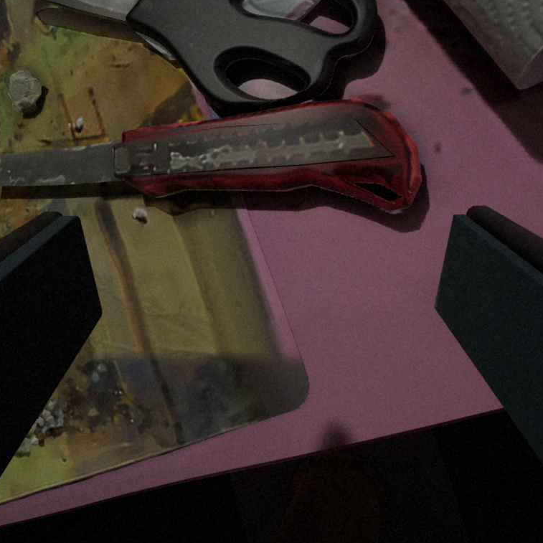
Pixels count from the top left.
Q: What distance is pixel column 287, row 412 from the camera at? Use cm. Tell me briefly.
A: 17.8 centimetres.
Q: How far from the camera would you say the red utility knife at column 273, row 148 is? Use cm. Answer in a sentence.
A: It's 16.5 centimetres away.
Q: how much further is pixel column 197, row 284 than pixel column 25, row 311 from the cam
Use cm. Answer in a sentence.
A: Pixel column 197, row 284 is 13.6 centimetres farther back.
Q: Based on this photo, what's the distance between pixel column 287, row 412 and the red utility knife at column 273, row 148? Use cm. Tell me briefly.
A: About 11.3 centimetres, straight-line.
